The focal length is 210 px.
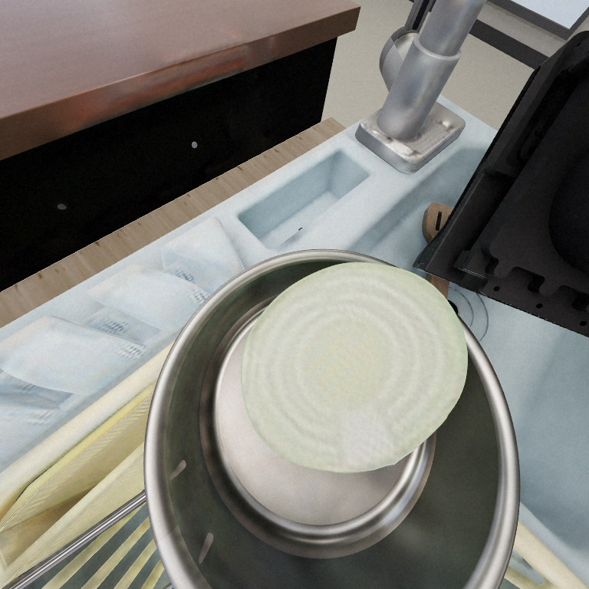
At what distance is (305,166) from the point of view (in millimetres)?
139

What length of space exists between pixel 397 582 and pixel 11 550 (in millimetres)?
113

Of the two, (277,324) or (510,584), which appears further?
(510,584)

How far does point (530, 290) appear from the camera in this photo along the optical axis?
0.306 ft

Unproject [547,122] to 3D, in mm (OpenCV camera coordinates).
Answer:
(106, -72, 87)

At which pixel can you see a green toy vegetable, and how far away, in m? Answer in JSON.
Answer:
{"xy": [326, 385], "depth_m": 0.056}

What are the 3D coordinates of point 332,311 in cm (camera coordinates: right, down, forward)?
(1.1, 0.5, 5.8)

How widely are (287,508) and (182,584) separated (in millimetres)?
37

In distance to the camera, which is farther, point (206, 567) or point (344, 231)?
point (344, 231)

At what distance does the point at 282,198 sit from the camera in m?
0.14

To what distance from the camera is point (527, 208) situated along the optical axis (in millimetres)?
82

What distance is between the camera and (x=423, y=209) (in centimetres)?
21.5

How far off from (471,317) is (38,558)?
265mm

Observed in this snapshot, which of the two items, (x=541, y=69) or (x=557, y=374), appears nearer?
(x=541, y=69)

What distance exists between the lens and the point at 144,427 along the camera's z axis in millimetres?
92

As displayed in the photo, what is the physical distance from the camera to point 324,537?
69mm

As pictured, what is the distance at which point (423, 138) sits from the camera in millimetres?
149

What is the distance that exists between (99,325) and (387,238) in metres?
0.21
